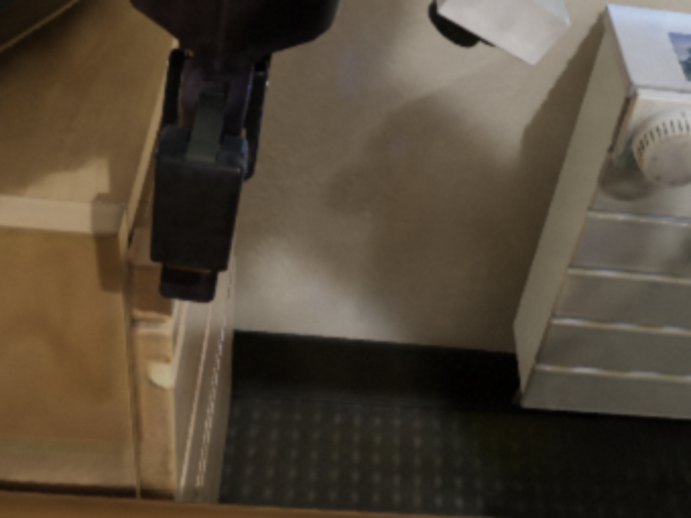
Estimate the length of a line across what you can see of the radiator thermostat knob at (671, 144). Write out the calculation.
Actual size ≈ 6.6 cm
Endpoints: (660, 109), (685, 184)
Apparent size = √((685 − 660)² + (184 − 109)²) = 79 px
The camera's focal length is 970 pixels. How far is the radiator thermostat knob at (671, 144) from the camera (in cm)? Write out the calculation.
Depth = focal length × actual size ÷ apparent size = 970 × 6.6 ÷ 79 = 81.0 cm
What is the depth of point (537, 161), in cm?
100.8
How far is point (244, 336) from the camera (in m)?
1.17
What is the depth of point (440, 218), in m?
1.06
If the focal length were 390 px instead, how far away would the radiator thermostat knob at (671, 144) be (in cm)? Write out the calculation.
Depth = focal length × actual size ÷ apparent size = 390 × 6.6 ÷ 79 = 32.6 cm
